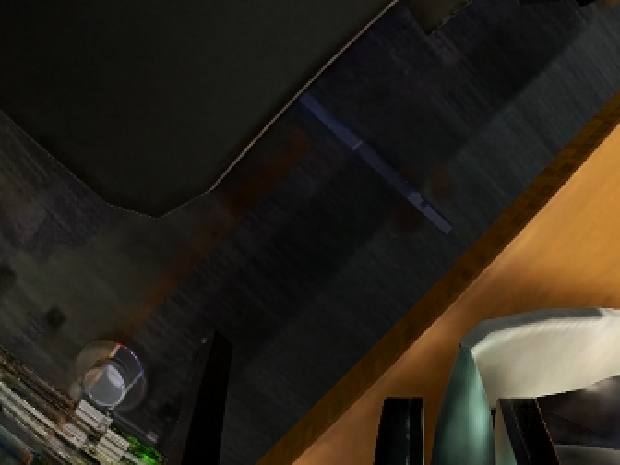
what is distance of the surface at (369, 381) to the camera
0.165 m
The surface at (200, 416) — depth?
0.566 m
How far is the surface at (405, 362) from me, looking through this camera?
0.161 m
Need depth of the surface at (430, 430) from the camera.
0.165 m
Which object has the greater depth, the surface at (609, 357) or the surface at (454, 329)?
the surface at (454, 329)
